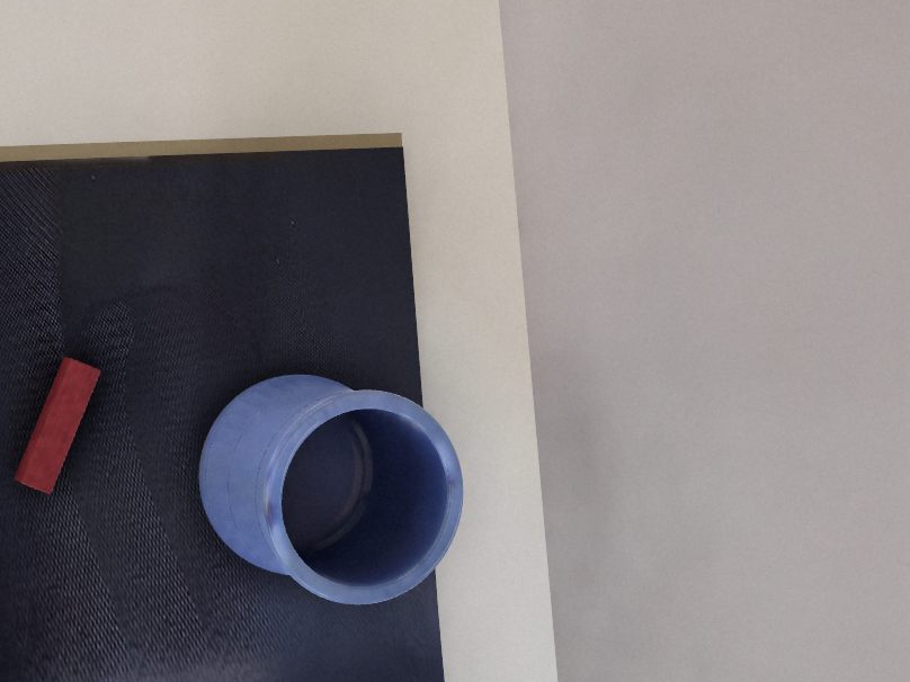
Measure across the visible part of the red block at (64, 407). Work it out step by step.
Actual size ≈ 4.4 cm
Edge pixels: (32, 487), (83, 362)
Size in pixels = √((83 − 32)² + (487 − 362)²) = 135 px
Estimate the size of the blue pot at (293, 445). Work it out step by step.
Actual size ≈ 9.2 cm
Edge pixels: (212, 425), (452, 540)
Size in pixels = √((452 − 212)² + (540 − 425)²) = 266 px
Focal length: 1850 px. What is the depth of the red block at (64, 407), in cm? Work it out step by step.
Depth = focal length × actual size / size in pixels = 1850 × 4.4 / 135 = 60.3 cm
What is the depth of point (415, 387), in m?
0.667
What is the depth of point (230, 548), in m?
0.646
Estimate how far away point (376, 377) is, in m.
0.661
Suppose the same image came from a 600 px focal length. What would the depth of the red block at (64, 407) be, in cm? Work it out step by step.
Depth = focal length × actual size / size in pixels = 600 × 4.4 / 135 = 19.6 cm
